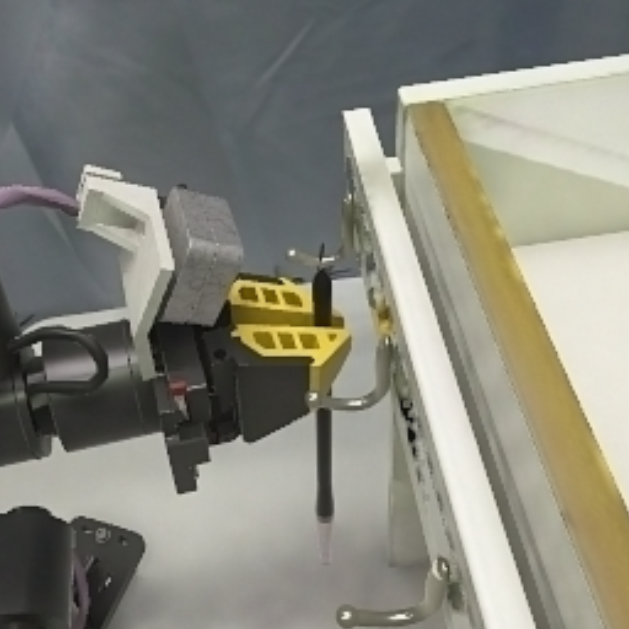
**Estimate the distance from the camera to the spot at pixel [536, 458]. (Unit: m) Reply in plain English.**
It's roughly 0.172 metres from the lens.

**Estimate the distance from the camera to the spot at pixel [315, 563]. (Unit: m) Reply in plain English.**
It's roughly 0.575 metres from the lens.

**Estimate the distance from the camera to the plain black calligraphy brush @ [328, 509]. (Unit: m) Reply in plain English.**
It's roughly 0.482 metres from the lens.

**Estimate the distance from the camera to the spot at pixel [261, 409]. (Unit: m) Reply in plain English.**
It's roughly 0.341 metres from the lens.

